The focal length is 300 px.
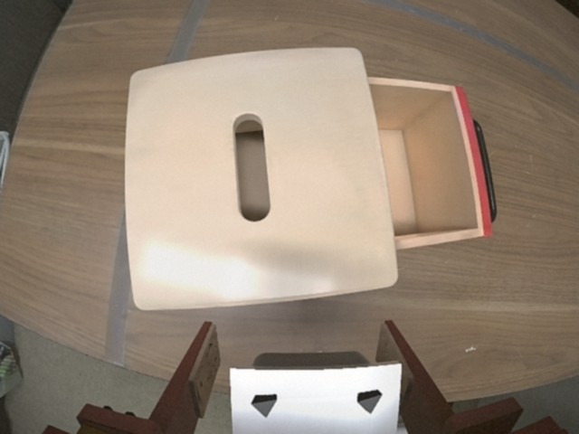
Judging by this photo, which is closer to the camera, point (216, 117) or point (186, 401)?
point (186, 401)

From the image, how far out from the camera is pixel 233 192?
15.7 centimetres

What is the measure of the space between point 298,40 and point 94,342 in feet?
1.272

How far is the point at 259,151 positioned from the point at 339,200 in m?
0.127

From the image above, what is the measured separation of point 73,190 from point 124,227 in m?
0.079

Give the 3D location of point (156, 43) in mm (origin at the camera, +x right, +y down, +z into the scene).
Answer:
(-152, -197, 280)

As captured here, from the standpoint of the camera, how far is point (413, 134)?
0.252 metres

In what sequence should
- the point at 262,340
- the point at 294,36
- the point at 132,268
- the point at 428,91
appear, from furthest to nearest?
1. the point at 294,36
2. the point at 262,340
3. the point at 428,91
4. the point at 132,268

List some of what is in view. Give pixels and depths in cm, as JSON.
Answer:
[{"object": "light wooden box", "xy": [302, 154], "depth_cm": 16.1}]

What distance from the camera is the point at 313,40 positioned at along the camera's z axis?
28.7cm

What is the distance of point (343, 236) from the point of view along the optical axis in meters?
0.158

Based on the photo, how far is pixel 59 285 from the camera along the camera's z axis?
0.829ft

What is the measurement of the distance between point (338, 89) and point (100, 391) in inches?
60.33

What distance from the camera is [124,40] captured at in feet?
0.916

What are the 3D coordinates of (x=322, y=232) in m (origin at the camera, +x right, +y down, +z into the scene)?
(0.017, 0.008, 0.158)

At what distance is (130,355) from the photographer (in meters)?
0.251

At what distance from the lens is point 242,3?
0.947 feet

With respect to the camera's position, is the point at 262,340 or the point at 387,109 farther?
the point at 262,340
